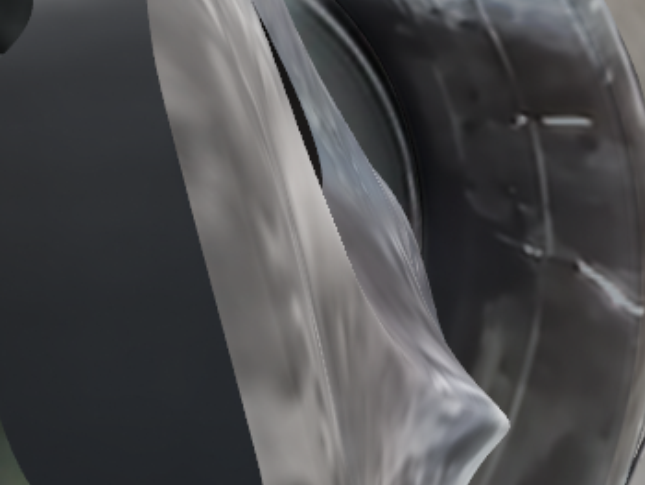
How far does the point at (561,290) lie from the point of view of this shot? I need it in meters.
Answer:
0.309 meters
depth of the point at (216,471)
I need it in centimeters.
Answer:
5.8 centimeters
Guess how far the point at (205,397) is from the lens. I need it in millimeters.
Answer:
57 millimeters
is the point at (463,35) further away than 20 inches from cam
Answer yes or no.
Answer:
No
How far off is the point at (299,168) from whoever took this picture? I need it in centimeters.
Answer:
9.0 centimeters
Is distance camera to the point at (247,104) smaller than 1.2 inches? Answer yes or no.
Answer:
No
